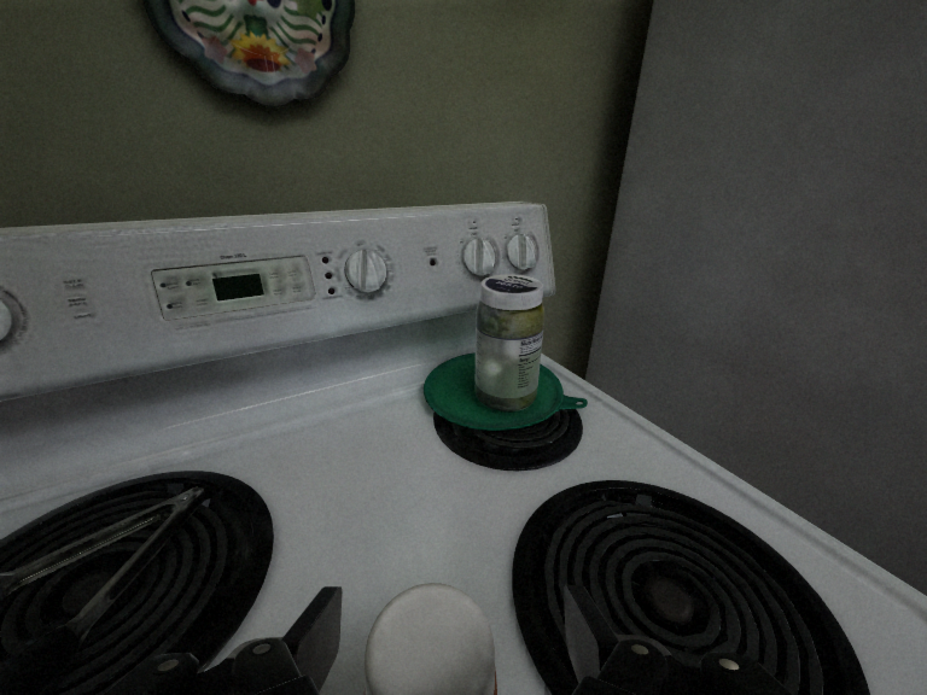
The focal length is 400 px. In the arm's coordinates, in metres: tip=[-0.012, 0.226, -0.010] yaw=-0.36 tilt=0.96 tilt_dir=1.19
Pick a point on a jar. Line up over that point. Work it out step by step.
Jar: pixel (496, 383)
Going straight down, the gripper lands at: (452, 635)
Gap right in the image ≈ 0.046 m
Gap up in the image ≈ 0.325 m
Image right, in the arm's axes = (cos(yaw), sin(yaw)) = (cos(-0.36), sin(-0.36)) = (0.936, -0.352)
Image up, in the arm's axes = (-sin(yaw), cos(yaw)) = (0.352, 0.936)
Move = gap right × image right + gap up × image up = 0.046 × (0.936, -0.352) + 0.325 × (0.352, 0.936) = (0.157, 0.288) m
Target = tip + move = (-0.012, 0.226) + (0.157, 0.288) = (0.145, 0.514) m
Distance to move = √(0.157² + 0.288²) = 0.328 m
Lined up to begin with (within 0.02 m)? 0.328 ≥ 0.02, so no
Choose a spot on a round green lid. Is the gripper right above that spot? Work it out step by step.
Round green lid: pixel (456, 395)
Going straight down, the gripper lands at: (452, 635)
Gap right in the image ≈ -0.002 m
Gap up in the image ≈ 0.368 m
Image right, in the arm's axes = (cos(yaw), sin(yaw)) = (cos(-0.36), sin(-0.36)) = (0.936, -0.352)
Image up, in the arm's axes = (-sin(yaw), cos(yaw)) = (0.352, 0.936)
Move = gap right × image right + gap up × image up = -0.002 × (0.936, -0.352) + 0.368 × (0.352, 0.936) = (0.128, 0.345) m
Target = tip + move = (-0.012, 0.226) + (0.128, 0.345) = (0.116, 0.571) m
Distance to move = √(0.128² + 0.345²) = 0.368 m
Lined up (within 0.02 m)? 0.368 ≥ 0.02, so no
